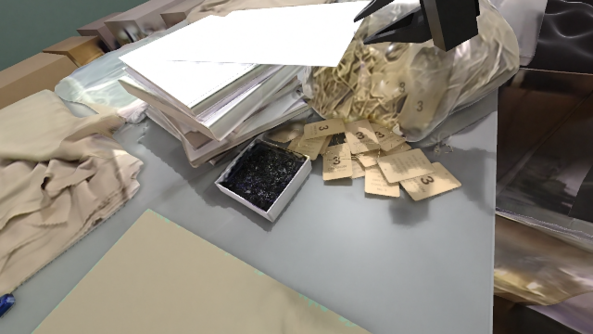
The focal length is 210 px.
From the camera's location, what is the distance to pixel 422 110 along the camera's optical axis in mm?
284

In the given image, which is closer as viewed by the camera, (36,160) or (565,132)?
(36,160)

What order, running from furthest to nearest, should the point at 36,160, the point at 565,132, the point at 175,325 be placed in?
the point at 565,132
the point at 36,160
the point at 175,325

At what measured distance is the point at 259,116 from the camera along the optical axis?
331mm

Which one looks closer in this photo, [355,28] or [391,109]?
[355,28]

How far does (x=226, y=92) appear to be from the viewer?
0.842 ft

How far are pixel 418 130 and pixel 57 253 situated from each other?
534 millimetres

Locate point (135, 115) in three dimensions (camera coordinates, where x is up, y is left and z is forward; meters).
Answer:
(0.115, 0.359, 0.465)

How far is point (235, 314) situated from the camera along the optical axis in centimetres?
20.7

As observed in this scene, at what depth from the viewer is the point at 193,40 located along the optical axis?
366 millimetres

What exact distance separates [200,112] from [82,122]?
1.408 feet

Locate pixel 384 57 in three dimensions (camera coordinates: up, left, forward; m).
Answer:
(0.172, -0.139, 0.327)

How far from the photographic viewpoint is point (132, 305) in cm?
22.9

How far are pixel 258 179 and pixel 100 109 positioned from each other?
54.5 cm

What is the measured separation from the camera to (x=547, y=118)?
66.7 centimetres

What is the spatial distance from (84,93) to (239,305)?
0.782 meters

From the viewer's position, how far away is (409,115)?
297 millimetres
